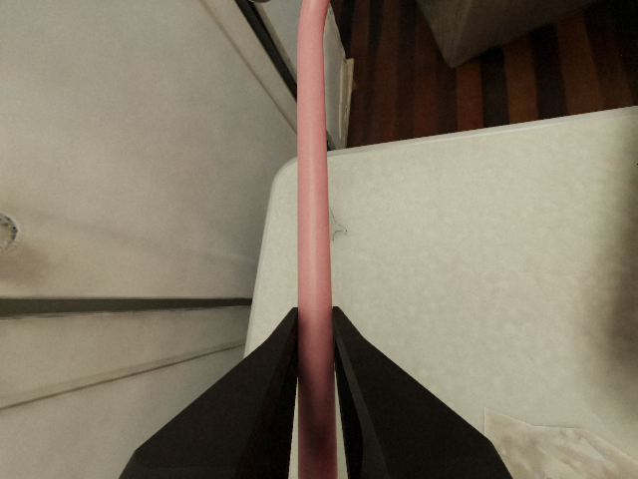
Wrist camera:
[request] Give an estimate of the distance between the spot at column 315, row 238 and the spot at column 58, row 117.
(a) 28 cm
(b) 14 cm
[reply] (a)
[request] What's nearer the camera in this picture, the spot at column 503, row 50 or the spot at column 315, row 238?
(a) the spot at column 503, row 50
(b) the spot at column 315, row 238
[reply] (b)
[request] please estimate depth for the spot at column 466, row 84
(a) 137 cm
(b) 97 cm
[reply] (b)
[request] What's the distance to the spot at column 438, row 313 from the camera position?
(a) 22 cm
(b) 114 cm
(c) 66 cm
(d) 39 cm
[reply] (a)
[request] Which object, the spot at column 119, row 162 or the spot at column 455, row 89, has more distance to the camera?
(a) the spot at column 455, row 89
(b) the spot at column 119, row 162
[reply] (a)
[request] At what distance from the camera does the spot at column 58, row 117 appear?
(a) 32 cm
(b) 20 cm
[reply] (b)
